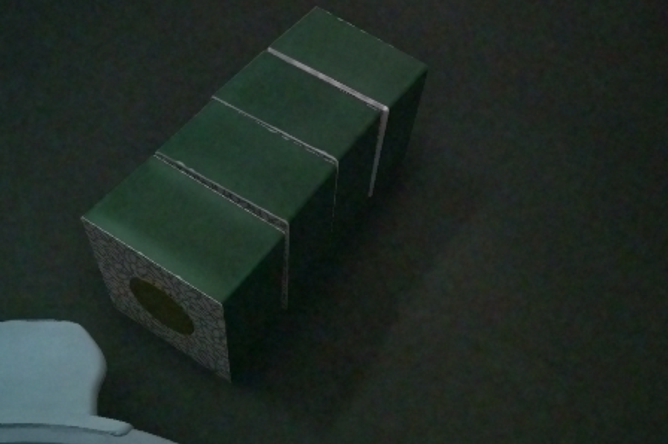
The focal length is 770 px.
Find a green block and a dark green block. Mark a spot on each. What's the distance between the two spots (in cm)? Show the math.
Green block: pixel (288, 88), depth ≈ 19.3 cm
Dark green block: pixel (342, 69), depth ≈ 19.9 cm
Offset in the image plane ≈ 1.4 cm
Depth offset = 19.9 - 19.3 = 0.6 cm
Straight-line distance = √(offset in the image plane² + depth offset²) = √(1.4² + 0.6²) = 1.5 cm
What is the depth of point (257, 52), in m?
0.258
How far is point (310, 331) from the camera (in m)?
0.194
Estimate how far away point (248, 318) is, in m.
0.171
